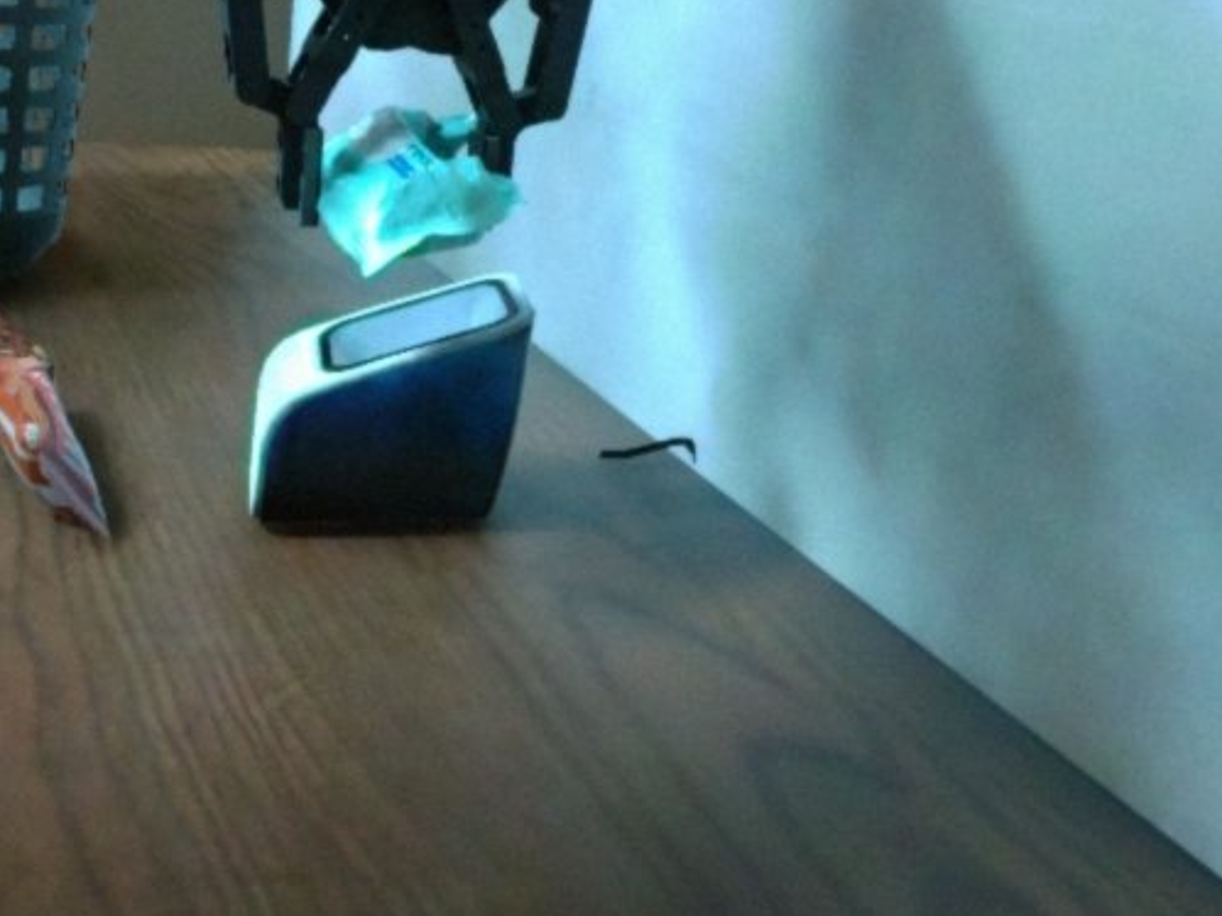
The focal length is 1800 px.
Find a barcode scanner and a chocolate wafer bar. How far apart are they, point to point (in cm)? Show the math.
Barcode scanner: at (427, 446), depth ≈ 72.1 cm
Chocolate wafer bar: at (18, 373), depth ≈ 75.3 cm
Offset in the image plane ≈ 18.1 cm
Depth offset = 75.3 − 72.1 = 3.2 cm
Total distance = √(offset in the image plane² + depth offset²) = √(18.1² + 3.2²) = 18.4 cm
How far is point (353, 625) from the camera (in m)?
0.64
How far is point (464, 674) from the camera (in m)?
0.61
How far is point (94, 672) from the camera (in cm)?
58.5
